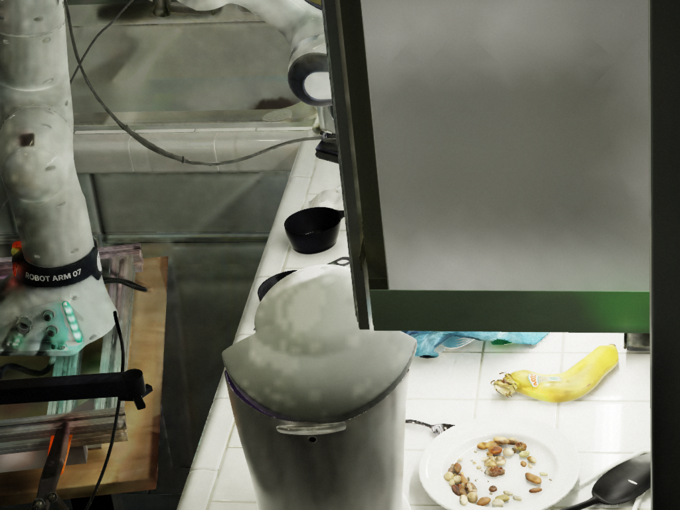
the spot at pixel column 653, row 334-the black serving spoon at column 615, row 490 closer to camera	spot at pixel column 653, row 334
the yellow banana at column 561, row 388-the spot at pixel column 348, row 498 closer to camera	spot at pixel column 348, row 498
the spot at pixel column 413, row 472-the spot at pixel column 335, row 364 closer to camera	spot at pixel column 335, row 364
the spot at pixel column 360, row 366-the spot at pixel column 657, row 339 closer to camera	spot at pixel column 657, row 339
the spot at pixel column 335, row 298 camera depth (m)	2.03
measured distance the black serving spoon at column 615, row 490 to the yellow banana at column 561, row 388 (m)	0.20
